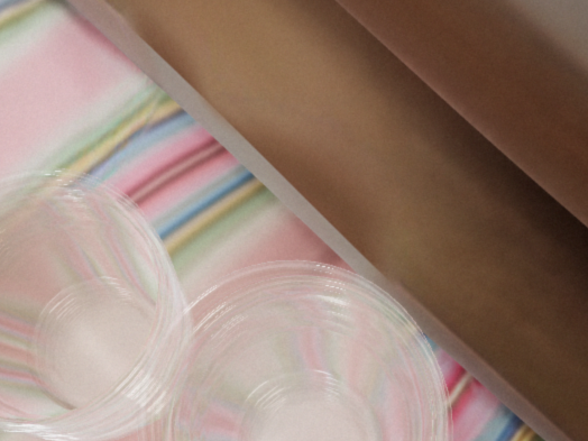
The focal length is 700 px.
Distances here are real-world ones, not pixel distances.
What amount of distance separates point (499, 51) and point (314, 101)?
0.151 metres

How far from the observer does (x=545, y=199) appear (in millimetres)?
223

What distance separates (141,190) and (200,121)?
0.151ft

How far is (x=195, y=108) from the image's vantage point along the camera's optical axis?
326 millimetres

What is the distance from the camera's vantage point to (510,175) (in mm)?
229

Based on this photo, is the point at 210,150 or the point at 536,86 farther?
the point at 210,150

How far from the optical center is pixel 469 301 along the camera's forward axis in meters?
0.244

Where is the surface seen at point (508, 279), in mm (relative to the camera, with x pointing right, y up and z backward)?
(70, -19, -233)

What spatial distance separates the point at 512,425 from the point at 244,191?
0.165 metres

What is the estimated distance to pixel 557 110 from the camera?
0.382 feet

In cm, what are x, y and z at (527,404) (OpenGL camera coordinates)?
(8.3, -6.5, -25.1)

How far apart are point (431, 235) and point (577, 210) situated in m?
0.106

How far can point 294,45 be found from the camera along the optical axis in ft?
0.878

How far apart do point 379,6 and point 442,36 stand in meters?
0.018

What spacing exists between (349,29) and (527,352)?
129 millimetres

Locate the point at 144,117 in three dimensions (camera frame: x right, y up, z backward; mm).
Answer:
(-80, 55, -373)

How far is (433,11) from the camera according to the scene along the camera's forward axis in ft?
0.411

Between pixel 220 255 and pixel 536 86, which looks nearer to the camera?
pixel 536 86

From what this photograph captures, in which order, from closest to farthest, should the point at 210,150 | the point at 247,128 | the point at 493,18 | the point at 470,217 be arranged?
1. the point at 493,18
2. the point at 470,217
3. the point at 247,128
4. the point at 210,150

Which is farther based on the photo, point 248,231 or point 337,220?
point 248,231

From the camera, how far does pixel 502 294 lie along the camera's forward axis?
9.28 inches

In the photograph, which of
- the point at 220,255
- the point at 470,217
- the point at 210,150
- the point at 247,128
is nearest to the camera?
the point at 470,217

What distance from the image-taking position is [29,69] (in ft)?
1.239
